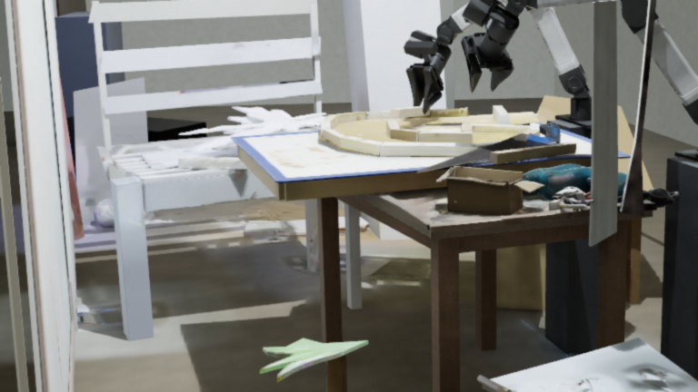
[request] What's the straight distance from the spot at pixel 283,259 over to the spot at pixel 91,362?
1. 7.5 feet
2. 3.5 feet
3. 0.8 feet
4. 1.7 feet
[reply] 2. 3.5 feet
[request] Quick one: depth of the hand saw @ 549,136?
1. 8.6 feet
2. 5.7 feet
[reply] 1. 8.6 feet
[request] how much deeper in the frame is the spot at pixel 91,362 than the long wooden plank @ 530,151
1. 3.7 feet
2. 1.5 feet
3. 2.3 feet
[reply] 2. 1.5 feet
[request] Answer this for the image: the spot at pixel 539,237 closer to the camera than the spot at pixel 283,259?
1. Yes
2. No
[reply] 1. Yes
